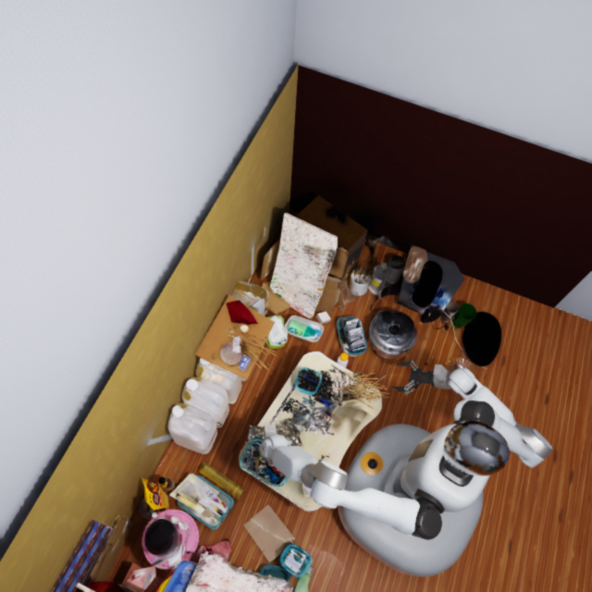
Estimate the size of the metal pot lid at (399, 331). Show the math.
Physical size ~ 23.8 cm
Opposite edges: (370, 331), (417, 331)
Size in pixels = 417 - 370 = 47 px
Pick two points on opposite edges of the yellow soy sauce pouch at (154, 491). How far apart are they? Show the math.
Physical size ~ 12.0 cm
Opposite edges: (153, 481), (158, 509)
Size in pixels = sqrt((158 - 153)**2 + (509 - 481)**2) = 28 px
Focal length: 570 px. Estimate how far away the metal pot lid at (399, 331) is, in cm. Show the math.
Distance = focal length * physical size / size in pixels = 570 * 23.8 / 47 = 288.6 cm
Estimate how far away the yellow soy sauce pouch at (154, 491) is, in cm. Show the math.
Distance = focal length * physical size / size in pixels = 570 * 12.0 / 28 = 244.3 cm
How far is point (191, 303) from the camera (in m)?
2.24
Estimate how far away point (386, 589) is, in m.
2.45
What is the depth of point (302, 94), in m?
2.57
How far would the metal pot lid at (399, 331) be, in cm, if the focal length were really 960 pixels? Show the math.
Distance = focal length * physical size / size in pixels = 960 * 23.8 / 47 = 486.1 cm
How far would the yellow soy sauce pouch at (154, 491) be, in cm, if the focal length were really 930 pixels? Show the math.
Distance = focal length * physical size / size in pixels = 930 * 12.0 / 28 = 398.6 cm
